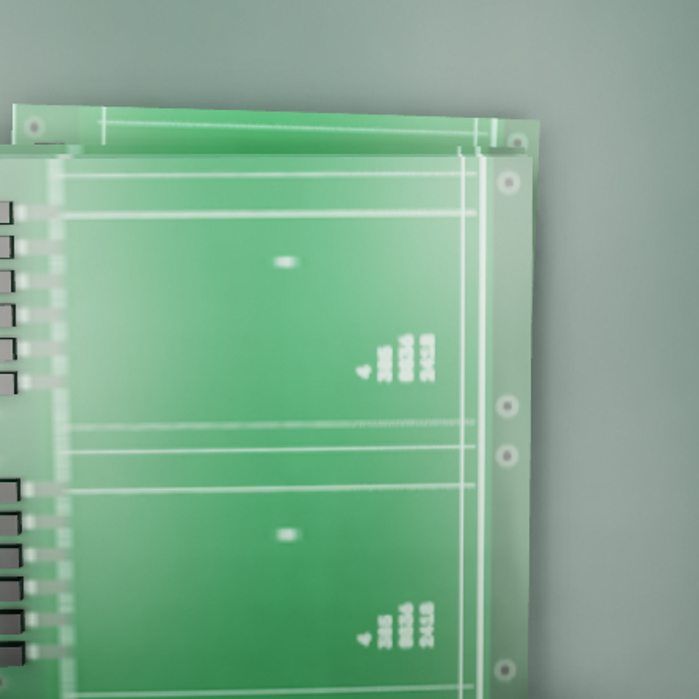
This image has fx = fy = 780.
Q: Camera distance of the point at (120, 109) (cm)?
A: 11.4cm
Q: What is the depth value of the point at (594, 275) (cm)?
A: 12.8cm
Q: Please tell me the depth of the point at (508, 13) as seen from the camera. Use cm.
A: 12.2cm
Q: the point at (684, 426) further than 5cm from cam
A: yes
